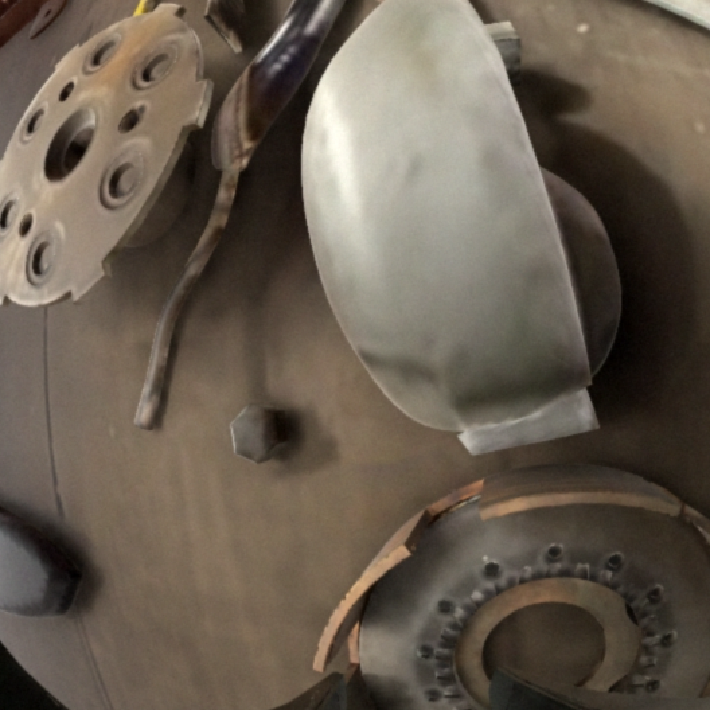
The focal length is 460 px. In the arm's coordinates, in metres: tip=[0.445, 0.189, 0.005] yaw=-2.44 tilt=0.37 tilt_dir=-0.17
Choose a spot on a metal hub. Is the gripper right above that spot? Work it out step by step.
Metal hub: at (100, 187)
Spot straight below the gripper: (430, 634)
Gap right in the picture ≈ -0.087 m
Gap up in the picture ≈ 0.122 m
Picture right, in the arm's axes = (cos(yaw), sin(yaw)) = (cos(-2.44), sin(-2.44)) = (-0.764, -0.645)
Picture up, in the arm's axes = (-sin(yaw), cos(yaw)) = (0.645, -0.764)
Move = gap right × picture right + gap up × picture up = -0.087 × (-0.764, -0.645) + 0.122 × (0.645, -0.764) = (0.145, -0.037) m
Target = tip + move = (0.445, 0.189) + (0.145, -0.037) = (0.590, 0.152) m
Distance to move = √(0.145² + (-0.037)²) = 0.150 m
Lined up (within 0.02 m)? 0.150 ≥ 0.02, so no
